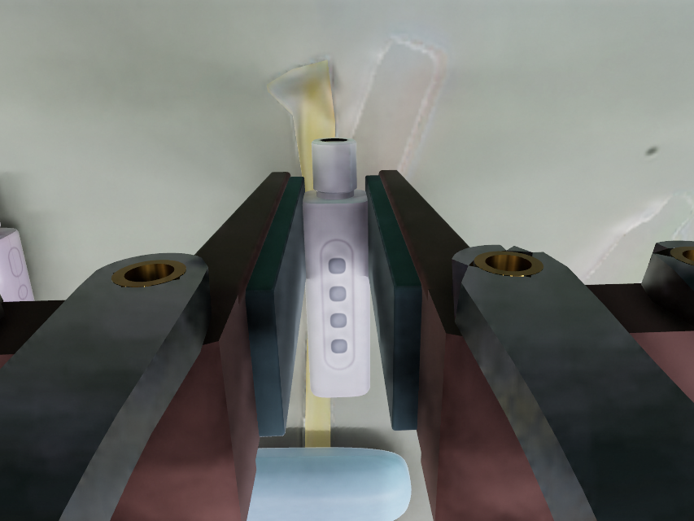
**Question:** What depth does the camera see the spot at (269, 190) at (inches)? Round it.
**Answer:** 4

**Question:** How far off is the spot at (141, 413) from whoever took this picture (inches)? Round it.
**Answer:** 1

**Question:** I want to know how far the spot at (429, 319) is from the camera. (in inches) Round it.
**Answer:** 2

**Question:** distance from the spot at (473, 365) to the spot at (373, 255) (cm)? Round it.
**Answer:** 5

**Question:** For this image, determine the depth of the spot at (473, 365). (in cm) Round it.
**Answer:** 4

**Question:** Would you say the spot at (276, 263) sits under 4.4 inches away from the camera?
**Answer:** Yes

